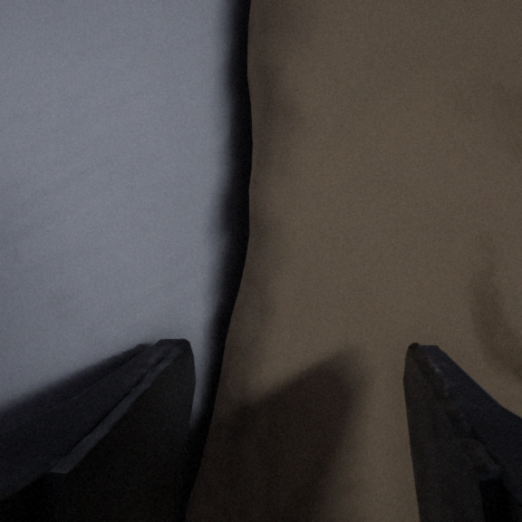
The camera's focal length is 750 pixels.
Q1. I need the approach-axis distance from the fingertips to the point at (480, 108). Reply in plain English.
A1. The point at (480, 108) is 7 cm ahead.

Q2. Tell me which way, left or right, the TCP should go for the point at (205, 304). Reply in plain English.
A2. Left, judging by the image.

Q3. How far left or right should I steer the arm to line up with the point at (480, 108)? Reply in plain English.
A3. 4 cm right, more or less.

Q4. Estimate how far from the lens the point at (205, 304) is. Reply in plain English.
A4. Maybe 16 cm.

